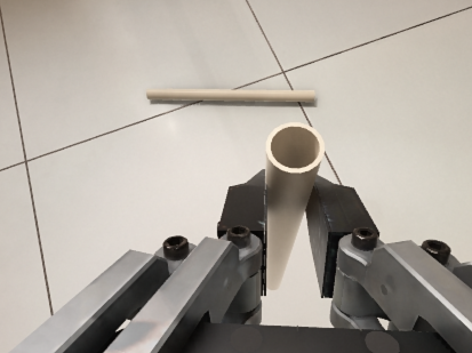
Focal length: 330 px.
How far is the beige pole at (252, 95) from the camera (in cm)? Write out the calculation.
Real size ≈ 24.8 cm
Opposite edges: (146, 94), (314, 96)
Size in the image = √((314 - 146)² + (96 - 94)²) = 168 px
Depth = focal length × real size / size in the image = 330 × 24.8 / 168 = 48.7 cm
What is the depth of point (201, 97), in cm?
48.6
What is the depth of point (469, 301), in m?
0.04
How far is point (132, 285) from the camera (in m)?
0.05
